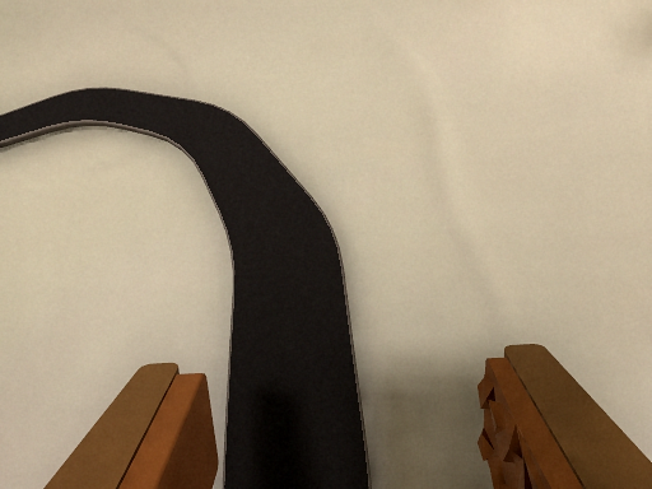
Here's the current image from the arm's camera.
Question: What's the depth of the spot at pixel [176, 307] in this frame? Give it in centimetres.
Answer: 11.2

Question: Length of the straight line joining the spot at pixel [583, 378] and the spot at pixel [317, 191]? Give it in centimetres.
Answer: 6.0

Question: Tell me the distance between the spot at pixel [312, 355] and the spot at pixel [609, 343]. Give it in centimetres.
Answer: 5.4

